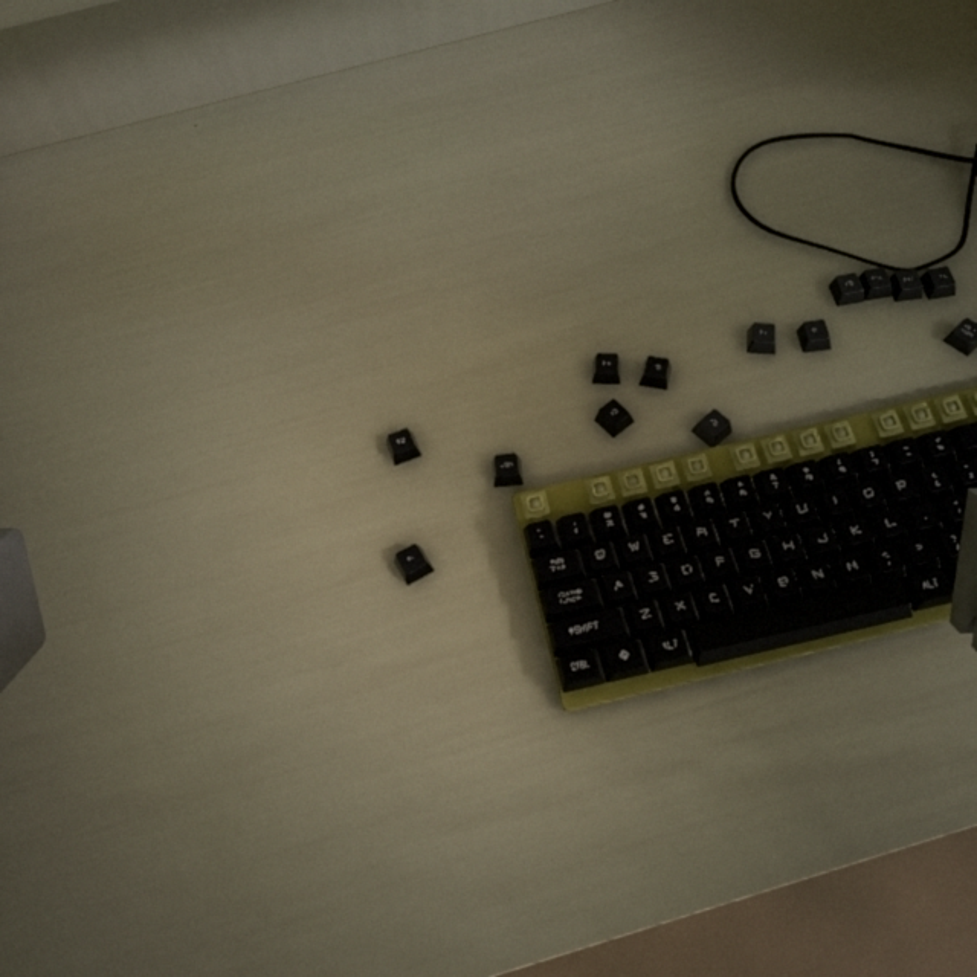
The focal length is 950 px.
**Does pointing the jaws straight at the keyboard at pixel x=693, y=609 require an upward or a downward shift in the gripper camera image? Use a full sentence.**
The gripper, to aim squarely at the keyboard at pixel x=693, y=609, must move in the image down.

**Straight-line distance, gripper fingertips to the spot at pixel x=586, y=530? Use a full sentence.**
The spot at pixel x=586, y=530 lies roughly 0.444 m from the fingertips.

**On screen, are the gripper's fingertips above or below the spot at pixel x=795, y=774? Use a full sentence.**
The gripper's fingertips appear above the spot at pixel x=795, y=774 in the image.

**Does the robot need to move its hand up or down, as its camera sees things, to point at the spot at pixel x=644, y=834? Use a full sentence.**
In this camera frame, the fingers aim at the spot at pixel x=644, y=834 once they move down.

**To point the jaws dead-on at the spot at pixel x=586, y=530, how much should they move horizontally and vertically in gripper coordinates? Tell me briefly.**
The gripper should go 0.050 m right and 0.169 m down.

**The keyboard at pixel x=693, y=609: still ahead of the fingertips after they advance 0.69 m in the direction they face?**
No.

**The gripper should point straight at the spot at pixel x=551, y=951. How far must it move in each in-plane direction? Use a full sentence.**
The planar move that aligns the end effector with the spot at pixel x=551, y=951 is 0.027 m right and 0.328 m down.

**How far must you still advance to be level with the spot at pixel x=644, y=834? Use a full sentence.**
Along the gripper's pointing direction, the spot at pixel x=644, y=834 lies ahead of the fingertips by 0.310 m.

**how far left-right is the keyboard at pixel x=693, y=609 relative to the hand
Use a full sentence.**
Centering the tool tip on the keyboard at pixel x=693, y=609 calls for a sideways translation of 0.104 m right.

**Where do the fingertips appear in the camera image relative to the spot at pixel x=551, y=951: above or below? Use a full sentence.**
In the camera image, the fingertips are above the spot at pixel x=551, y=951.

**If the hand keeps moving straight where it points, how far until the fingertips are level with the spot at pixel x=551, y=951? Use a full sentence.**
Depth-wise, along the approach, the spot at pixel x=551, y=951 lies in front of the fingers by 0.273 m.

